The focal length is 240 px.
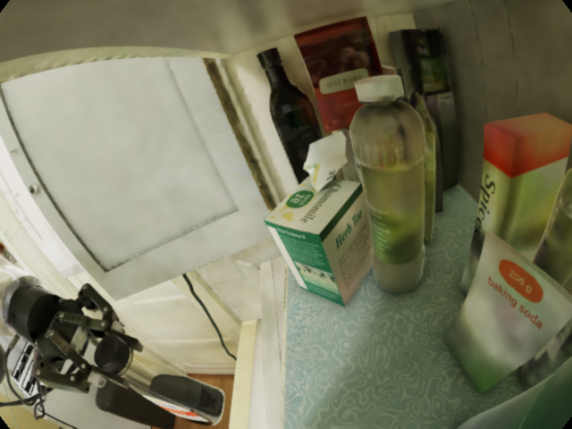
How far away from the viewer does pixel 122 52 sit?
8.8 centimetres

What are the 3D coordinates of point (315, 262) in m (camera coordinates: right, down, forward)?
(0.027, 0.043, 0.215)

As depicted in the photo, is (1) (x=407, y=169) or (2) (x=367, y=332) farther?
(2) (x=367, y=332)

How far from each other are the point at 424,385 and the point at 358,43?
1.180 feet

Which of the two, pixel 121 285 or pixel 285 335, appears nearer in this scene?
pixel 285 335

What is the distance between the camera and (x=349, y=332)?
21.7 centimetres

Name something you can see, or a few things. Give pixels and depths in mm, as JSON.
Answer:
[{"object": "plastic bottle", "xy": [403, 146], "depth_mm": 140}, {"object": "baking soda pouch", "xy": [492, 316], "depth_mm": 99}, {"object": "dark bottle", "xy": [298, 125], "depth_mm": 309}]

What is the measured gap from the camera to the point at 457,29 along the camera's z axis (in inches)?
7.13

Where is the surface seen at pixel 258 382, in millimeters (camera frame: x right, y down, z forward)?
(-70, 433, 517)

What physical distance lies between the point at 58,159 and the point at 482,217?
552 mm

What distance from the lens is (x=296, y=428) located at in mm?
152

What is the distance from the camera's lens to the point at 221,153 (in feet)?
1.100

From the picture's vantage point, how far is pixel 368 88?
136mm

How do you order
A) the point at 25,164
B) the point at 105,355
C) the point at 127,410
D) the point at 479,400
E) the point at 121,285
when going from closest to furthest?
the point at 479,400, the point at 105,355, the point at 25,164, the point at 121,285, the point at 127,410

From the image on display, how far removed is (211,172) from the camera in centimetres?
35.3

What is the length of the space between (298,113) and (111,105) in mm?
276

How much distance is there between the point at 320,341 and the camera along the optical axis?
22.0 centimetres

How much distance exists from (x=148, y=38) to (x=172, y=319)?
118.8cm
